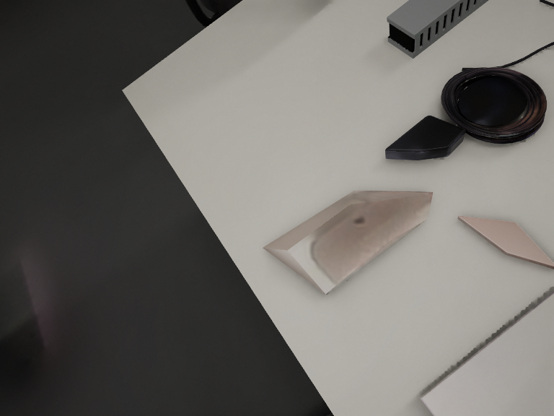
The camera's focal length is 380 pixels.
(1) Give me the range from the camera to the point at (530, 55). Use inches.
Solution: 17.7 inches.
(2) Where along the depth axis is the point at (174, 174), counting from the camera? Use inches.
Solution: 59.5 inches.
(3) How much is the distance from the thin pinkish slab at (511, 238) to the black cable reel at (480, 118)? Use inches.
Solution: 5.5 inches.
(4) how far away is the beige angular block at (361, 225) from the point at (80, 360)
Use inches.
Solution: 49.9 inches.
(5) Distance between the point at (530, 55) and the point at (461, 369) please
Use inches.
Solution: 14.7 inches.
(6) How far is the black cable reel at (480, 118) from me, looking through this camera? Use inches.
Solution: 16.7 inches.
